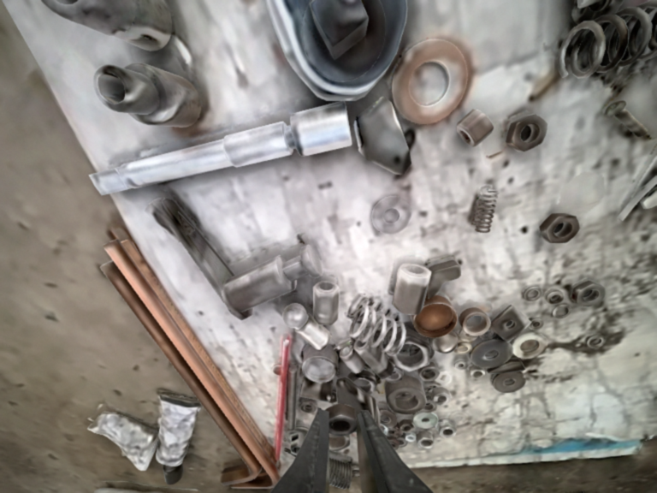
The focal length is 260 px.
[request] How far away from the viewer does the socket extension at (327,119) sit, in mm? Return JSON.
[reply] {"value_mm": 103}
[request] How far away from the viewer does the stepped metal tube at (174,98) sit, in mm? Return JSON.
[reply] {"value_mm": 101}
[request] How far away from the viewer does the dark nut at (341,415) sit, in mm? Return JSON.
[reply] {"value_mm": 105}
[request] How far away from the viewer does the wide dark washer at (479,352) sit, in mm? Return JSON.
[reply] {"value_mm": 162}
